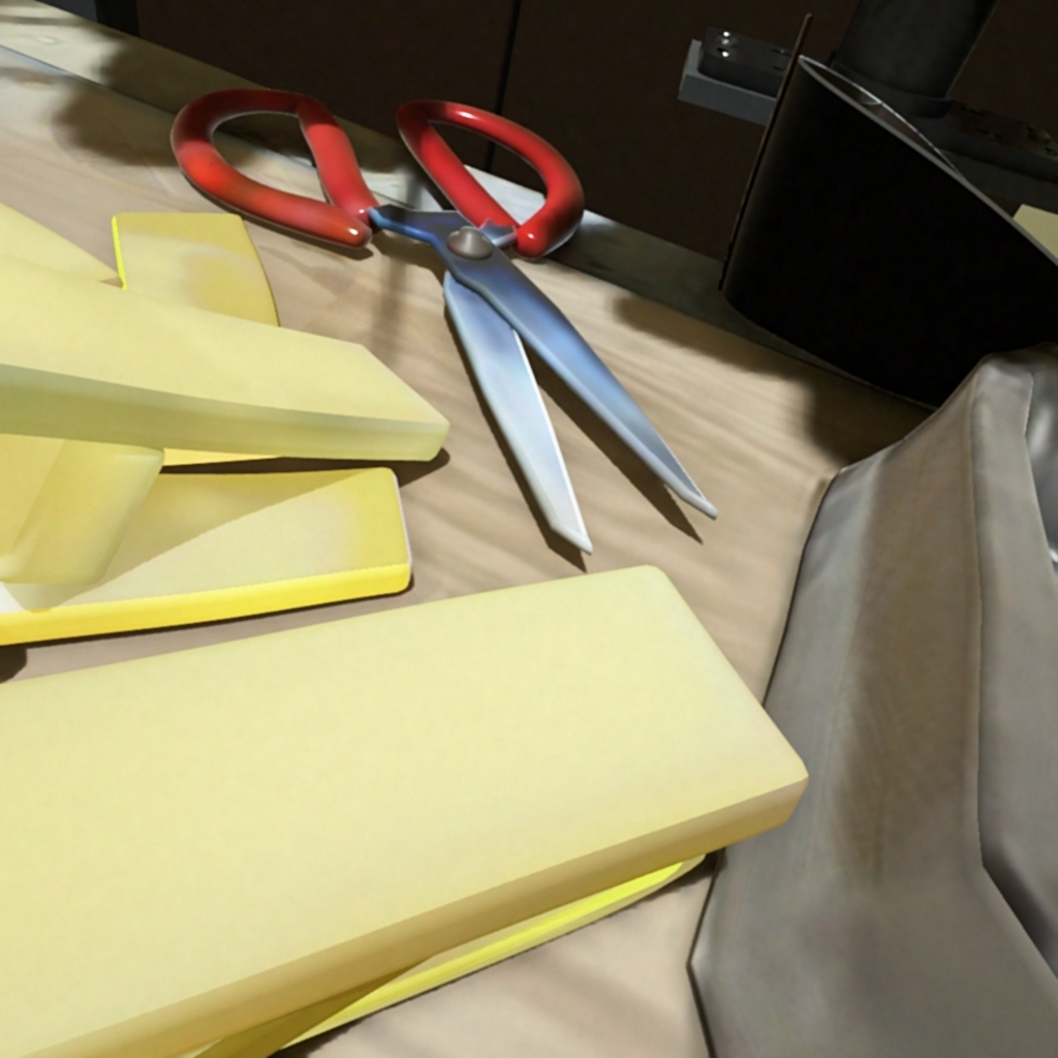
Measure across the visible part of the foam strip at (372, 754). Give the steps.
True size ≈ 3.2 cm
Endpoints: (347, 619), (413, 963)
Apparent size = √((413 − 347)² + (963 − 619)²) = 350 px
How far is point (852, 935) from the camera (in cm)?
8.4
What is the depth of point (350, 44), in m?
1.162
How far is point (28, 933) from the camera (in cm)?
5.6
